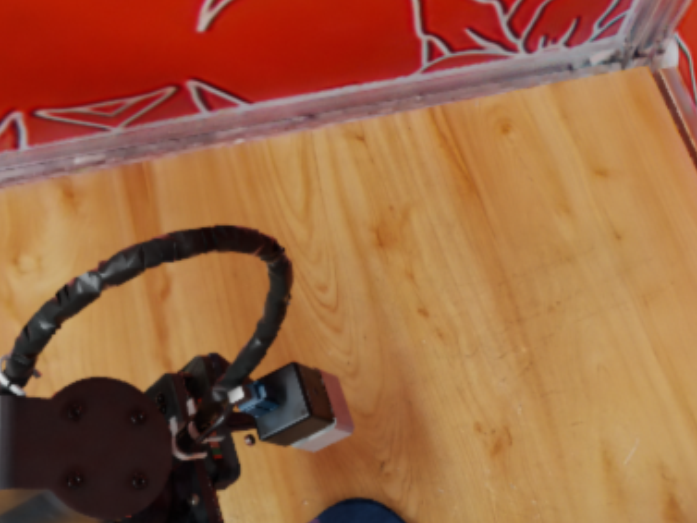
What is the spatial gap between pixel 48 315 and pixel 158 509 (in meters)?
0.169

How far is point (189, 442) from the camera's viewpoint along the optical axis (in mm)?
452

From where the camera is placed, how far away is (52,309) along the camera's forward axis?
336 mm

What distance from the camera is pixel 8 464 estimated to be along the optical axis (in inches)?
14.16

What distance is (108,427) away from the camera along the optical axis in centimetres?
38.9

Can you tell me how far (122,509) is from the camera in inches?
14.96

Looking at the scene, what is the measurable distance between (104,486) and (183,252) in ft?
0.349

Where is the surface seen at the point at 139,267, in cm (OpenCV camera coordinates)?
(-6.9, 0.2, 32.8)

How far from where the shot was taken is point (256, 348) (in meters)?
0.417

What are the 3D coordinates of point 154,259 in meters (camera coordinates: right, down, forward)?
(-0.064, -0.001, 0.329)

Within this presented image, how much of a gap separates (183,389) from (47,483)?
0.471 ft

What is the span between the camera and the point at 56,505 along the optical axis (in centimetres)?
36.9

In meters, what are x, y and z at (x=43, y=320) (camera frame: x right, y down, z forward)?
(-0.103, 0.020, 0.340)

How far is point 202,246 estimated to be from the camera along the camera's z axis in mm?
337

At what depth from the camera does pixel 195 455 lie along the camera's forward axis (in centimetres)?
45.7
